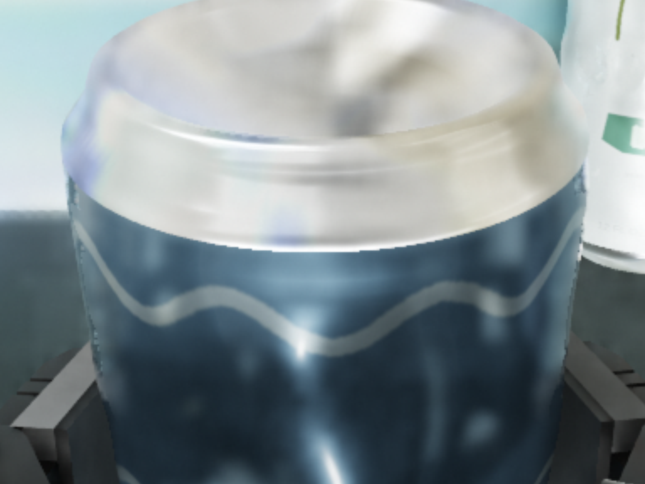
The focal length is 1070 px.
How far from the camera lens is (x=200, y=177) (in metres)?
0.090

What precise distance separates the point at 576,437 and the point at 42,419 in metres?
0.061

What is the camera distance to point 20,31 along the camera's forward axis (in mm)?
363

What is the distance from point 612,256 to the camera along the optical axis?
1.065 feet

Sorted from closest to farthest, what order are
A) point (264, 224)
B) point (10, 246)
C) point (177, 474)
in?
point (264, 224), point (177, 474), point (10, 246)

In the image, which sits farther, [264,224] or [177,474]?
[177,474]

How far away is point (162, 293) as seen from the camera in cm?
9.4

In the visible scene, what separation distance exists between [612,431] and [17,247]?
1.016 ft

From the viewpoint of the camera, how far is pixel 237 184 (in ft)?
0.291

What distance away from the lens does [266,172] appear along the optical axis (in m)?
0.088

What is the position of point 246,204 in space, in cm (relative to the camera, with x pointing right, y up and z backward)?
(-0.6, 0.3, -8.8)

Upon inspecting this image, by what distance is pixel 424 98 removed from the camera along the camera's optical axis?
0.114m

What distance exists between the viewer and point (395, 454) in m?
0.099

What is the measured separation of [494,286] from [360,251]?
0.54 inches

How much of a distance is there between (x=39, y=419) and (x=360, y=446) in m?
0.041

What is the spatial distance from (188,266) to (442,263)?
0.070 ft

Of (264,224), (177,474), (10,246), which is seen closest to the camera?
(264,224)

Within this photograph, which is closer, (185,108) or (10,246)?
(185,108)

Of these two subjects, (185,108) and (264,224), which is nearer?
(264,224)

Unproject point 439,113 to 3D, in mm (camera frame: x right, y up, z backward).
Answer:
(12, 13, -111)

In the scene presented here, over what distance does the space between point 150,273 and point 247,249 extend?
0.011 meters

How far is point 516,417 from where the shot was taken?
10.4cm

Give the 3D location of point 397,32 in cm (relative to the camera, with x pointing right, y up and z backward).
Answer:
(0.8, 2.3, -12.1)
